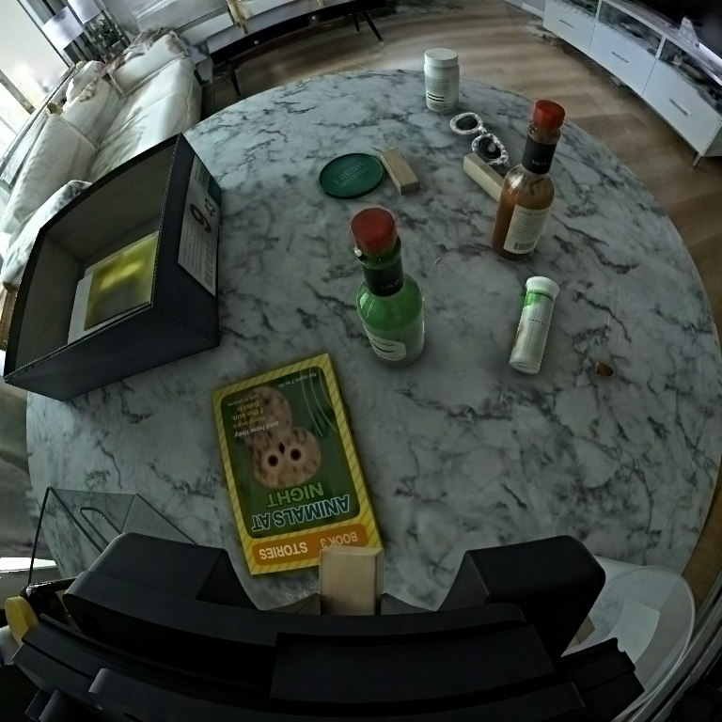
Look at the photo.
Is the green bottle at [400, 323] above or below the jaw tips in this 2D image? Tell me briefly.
The green bottle at [400, 323] appears above the jaw tips in the 2D image.

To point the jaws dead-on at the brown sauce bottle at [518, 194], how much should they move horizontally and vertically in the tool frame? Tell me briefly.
Just 14 centimeters right and 21 centimeters up.

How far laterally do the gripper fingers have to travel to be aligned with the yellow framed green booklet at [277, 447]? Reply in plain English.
7 centimeters left to line up with the yellow framed green booklet at [277, 447].

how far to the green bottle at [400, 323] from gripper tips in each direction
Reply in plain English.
3 centimeters right, 10 centimeters up and 14 centimeters forward, relative to the hand.

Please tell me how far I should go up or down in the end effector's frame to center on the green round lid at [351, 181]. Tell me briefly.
26 centimeters up relative to the gripper axis.

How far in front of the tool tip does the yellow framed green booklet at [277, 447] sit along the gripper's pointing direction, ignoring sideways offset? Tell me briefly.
19 centimeters in the pointing direction.

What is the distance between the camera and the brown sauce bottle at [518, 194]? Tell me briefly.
I'd estimate 26 centimeters.

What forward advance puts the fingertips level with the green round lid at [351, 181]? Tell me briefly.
Around 34 centimeters forward.

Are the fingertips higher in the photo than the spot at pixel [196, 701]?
Yes.

